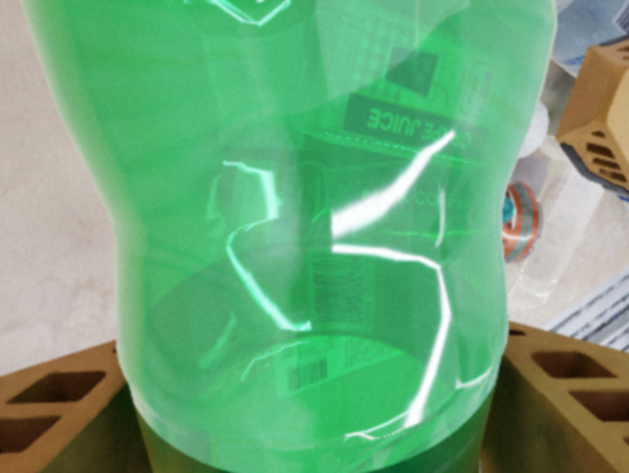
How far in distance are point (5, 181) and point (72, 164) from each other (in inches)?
1.03

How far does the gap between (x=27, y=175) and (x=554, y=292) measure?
0.41 meters

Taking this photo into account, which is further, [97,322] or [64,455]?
[97,322]

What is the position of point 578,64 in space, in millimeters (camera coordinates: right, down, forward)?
(163, -106, 232)

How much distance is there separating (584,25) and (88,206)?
27.2 centimetres

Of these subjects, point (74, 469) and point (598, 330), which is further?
point (598, 330)

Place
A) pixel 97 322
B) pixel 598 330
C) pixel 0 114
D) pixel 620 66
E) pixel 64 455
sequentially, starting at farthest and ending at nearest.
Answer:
pixel 598 330
pixel 97 322
pixel 0 114
pixel 620 66
pixel 64 455

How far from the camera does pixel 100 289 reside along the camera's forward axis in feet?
0.72

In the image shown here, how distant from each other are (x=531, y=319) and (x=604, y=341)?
149 millimetres

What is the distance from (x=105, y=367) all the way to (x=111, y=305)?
6.49 inches

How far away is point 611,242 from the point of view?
377mm

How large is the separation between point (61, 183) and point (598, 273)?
0.45m

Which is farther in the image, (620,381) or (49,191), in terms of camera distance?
(49,191)

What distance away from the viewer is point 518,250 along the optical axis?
0.23 m

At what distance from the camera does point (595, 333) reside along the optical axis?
459mm

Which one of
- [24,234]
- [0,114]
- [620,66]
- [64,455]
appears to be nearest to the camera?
[64,455]

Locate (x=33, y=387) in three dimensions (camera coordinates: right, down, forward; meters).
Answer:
(-0.044, 0.024, 0.071)

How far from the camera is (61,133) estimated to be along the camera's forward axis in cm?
18.7

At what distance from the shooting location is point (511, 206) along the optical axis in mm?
224

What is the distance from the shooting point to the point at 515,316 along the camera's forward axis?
36.0 cm

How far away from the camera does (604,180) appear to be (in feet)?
0.51

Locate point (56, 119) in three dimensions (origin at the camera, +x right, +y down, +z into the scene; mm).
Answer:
(-111, -51, 184)

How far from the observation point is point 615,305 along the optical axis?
459mm
